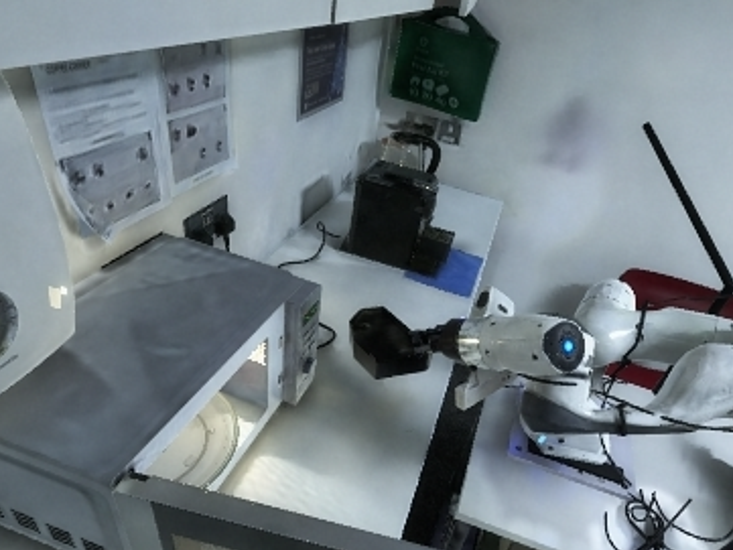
Seen from the camera, the silver microwave located at (x=161, y=305) lies at a depth of 0.74 m.
Between the black coffee machine located at (x=378, y=224) and the silver microwave located at (x=161, y=305), the distance is 0.72 m.
The range from the camera to point (x=41, y=100) is 0.65 m.
The distance between the lens and the black coffee machine located at (x=378, y=224) is 1.34 m.
